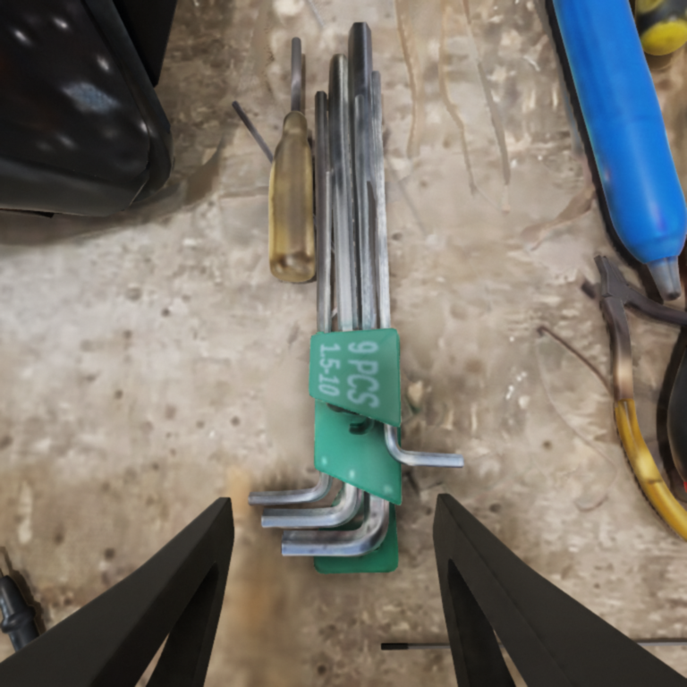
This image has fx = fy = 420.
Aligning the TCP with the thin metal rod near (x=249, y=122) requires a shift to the left.
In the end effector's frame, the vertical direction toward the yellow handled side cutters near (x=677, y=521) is down.
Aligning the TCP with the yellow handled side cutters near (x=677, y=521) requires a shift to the right.
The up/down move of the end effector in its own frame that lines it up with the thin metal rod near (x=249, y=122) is 10.1 cm up.
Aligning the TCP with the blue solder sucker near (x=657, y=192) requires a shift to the right.
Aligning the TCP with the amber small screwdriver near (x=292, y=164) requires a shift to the left.
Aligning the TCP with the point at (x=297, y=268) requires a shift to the left.
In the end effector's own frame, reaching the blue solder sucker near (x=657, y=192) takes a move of 12.6 cm to the right, 7.3 cm up and 9.2 cm forward.
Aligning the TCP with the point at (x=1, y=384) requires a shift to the left.
